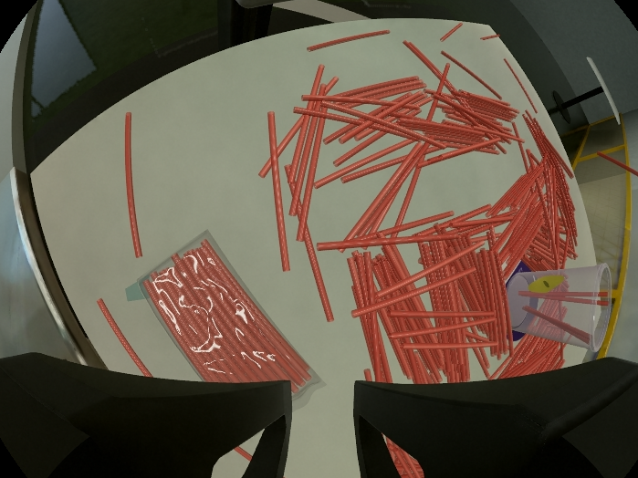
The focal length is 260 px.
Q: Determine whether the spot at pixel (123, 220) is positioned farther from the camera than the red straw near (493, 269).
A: no
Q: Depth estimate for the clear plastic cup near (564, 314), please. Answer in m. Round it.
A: Somewhere near 0.17 metres.
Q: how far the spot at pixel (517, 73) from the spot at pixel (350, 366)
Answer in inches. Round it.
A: Best guess: 24 inches.
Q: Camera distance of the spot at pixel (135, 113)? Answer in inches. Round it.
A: About 7 inches from the camera.
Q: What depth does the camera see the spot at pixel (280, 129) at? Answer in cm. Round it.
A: Its depth is about 20 centimetres.
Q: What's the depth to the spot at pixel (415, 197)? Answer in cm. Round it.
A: That's 23 centimetres.
